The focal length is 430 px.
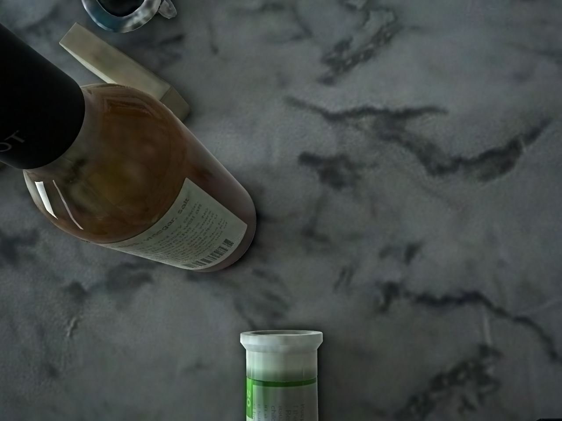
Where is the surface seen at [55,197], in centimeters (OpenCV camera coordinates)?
(-5.9, -0.3, 11.1)

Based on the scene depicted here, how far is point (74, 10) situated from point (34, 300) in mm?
176

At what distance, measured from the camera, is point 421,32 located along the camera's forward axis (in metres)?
0.217

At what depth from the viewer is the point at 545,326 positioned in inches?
6.90

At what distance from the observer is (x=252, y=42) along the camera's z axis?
23.5 centimetres

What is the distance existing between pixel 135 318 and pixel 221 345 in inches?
1.82

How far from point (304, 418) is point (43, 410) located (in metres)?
0.135

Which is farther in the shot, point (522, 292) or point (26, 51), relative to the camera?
point (522, 292)

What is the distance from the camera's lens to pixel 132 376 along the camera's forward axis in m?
0.203

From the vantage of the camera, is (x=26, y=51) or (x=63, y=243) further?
(x=63, y=243)

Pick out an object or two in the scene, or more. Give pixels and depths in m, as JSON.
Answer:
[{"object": "brown sauce bottle", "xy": [107, 176], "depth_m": 0.109}]

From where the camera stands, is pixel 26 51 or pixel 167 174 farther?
pixel 167 174

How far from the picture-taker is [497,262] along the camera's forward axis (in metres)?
0.184

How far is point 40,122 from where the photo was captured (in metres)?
0.089

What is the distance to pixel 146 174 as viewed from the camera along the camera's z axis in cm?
11.5

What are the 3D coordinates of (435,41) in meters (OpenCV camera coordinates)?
(0.077, -0.085, 0.214)

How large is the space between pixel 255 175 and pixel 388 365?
0.108 meters

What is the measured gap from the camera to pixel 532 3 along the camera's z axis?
0.209 metres
